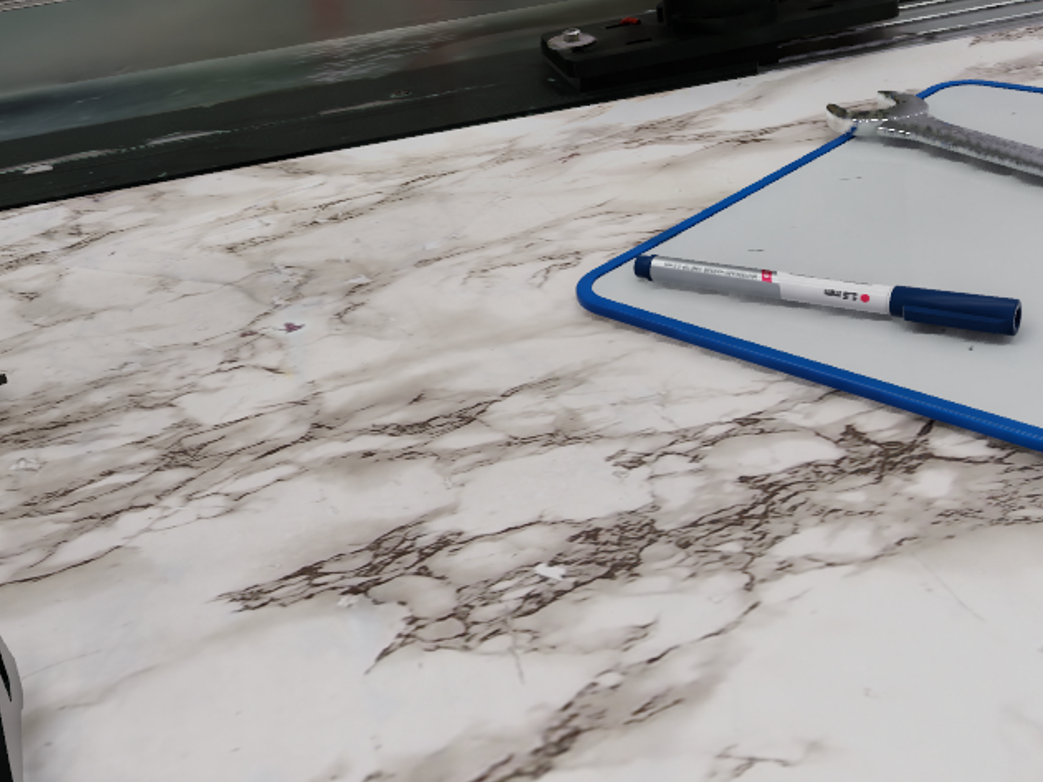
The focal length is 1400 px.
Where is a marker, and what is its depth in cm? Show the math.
Pixel: (787, 283)
Opposite edges: (634, 264), (888, 300)
Apparent size = √((888 − 634)² + (300 − 264)²) = 257 px
Physical size ≈ 9.8 cm
Distance = focal length × physical size ÷ apparent size = 1400 × 9.8 ÷ 257 = 53.4 cm
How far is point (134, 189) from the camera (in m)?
0.721
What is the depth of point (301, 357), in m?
0.520
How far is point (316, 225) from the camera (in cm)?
64.3
